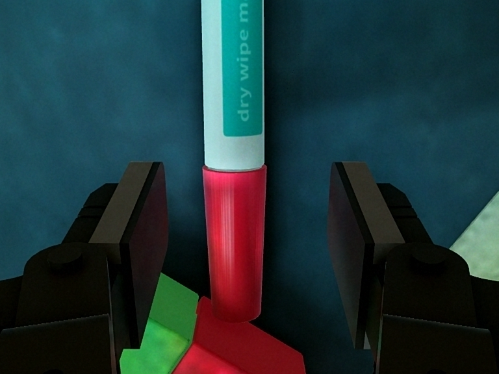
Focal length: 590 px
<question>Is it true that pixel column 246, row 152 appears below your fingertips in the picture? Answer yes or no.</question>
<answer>no</answer>
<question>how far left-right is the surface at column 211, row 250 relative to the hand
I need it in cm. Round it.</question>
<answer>left by 1 cm</answer>
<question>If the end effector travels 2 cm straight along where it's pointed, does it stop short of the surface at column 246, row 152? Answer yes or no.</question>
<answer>yes</answer>
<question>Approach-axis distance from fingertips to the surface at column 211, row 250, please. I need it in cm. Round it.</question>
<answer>3 cm</answer>
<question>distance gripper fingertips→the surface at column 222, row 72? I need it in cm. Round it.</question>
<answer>5 cm</answer>
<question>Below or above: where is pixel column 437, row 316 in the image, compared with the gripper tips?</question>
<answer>below</answer>
